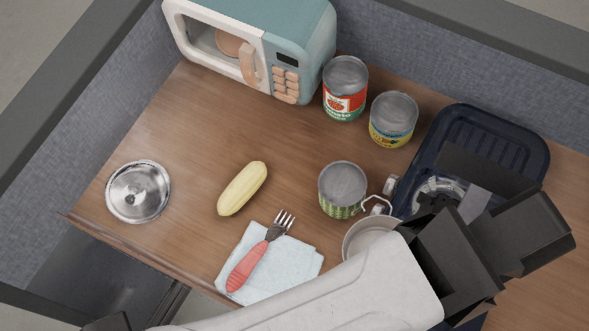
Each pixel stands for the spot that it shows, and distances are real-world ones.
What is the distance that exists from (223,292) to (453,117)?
0.382 m

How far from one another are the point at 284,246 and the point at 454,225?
405 millimetres

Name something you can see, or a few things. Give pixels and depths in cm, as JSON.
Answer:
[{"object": "yellow corn cob", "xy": [228, 202], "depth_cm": 79.3}, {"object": "pineapple can", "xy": [396, 140], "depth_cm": 81.5}, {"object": "silver pot lid", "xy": [146, 192], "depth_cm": 82.3}]

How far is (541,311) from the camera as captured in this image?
2.445ft

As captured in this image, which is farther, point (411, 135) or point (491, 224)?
point (411, 135)

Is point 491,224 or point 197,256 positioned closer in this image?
point 491,224

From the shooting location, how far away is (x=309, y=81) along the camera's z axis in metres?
0.791

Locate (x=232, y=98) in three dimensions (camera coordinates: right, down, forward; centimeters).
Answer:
(-9.1, -9.9, 88.2)

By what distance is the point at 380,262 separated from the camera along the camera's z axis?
1.238 ft

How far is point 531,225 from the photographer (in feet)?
1.437

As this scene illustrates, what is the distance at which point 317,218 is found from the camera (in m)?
0.806

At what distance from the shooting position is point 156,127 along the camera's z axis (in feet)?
2.858

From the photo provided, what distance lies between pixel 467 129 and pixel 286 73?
253 millimetres

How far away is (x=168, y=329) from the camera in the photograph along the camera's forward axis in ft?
1.067

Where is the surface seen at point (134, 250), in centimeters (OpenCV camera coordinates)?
(-21.5, 11.4, 80.4)

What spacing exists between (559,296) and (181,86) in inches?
23.45

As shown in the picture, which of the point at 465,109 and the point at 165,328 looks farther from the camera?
the point at 465,109

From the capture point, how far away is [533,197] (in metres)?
0.442
